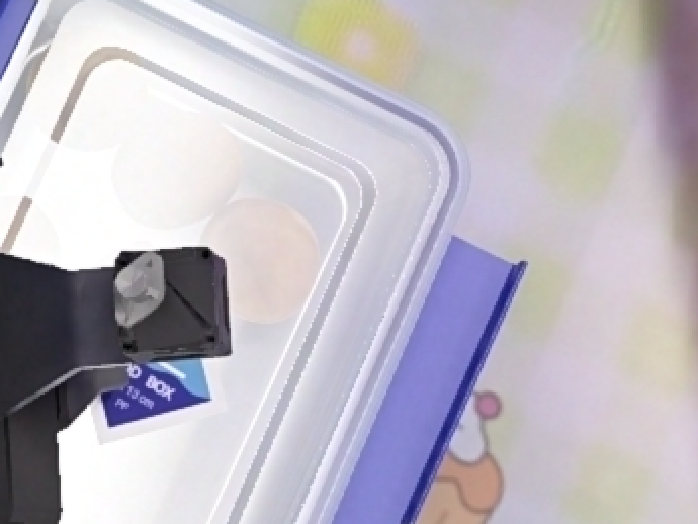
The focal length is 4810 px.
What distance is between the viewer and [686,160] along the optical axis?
1.485m

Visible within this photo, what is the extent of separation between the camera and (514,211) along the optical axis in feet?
4.814

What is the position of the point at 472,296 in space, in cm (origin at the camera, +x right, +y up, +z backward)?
(3.6, -1.0, -139.9)

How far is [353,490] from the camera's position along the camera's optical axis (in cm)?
138.0

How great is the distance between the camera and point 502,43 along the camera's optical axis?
4.842ft

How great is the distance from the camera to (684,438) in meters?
1.469

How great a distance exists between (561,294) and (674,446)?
58 millimetres

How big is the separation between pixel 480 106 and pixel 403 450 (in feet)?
0.441

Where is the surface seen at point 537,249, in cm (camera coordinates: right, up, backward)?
(5.7, 0.4, -146.7)

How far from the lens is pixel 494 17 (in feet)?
4.844

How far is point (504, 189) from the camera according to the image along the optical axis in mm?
1468

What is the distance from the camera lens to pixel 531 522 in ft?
4.761

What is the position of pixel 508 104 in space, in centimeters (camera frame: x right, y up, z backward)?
(4.9, 4.8, -147.3)

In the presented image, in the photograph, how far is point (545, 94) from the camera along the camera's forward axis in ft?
4.844
